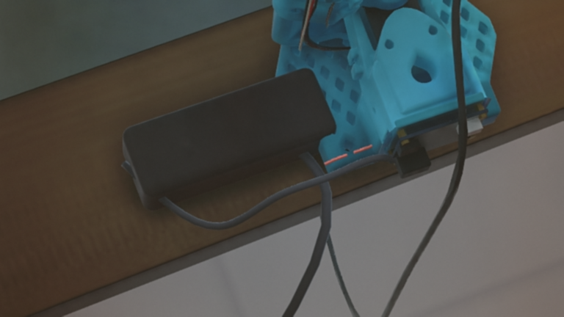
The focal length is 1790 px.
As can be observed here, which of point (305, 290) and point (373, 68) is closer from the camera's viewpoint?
point (373, 68)

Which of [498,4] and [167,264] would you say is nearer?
[167,264]

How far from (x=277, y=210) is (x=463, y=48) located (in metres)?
0.123

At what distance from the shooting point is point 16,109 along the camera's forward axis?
857mm

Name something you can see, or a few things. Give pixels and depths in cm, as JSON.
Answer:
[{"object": "power supply brick", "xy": [302, 118], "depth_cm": 83.3}]

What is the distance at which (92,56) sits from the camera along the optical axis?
86.7 centimetres

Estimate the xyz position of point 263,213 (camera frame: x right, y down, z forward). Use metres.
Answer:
(-0.009, 0.026, 0.849)

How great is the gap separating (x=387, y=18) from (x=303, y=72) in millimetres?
62

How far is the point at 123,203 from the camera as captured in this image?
2.772 feet

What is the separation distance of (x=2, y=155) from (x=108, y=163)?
0.164ft

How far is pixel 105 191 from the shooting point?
846 millimetres

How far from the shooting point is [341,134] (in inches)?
32.94

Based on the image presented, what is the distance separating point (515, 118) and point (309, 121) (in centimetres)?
10.9

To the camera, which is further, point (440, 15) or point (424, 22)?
point (440, 15)

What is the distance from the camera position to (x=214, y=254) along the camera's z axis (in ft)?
2.823

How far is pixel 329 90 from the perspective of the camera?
33.18 inches

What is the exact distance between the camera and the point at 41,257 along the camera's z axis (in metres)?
0.833

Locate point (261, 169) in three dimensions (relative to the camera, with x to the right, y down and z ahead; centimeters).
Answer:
(-0.9, 0.5, 84.4)
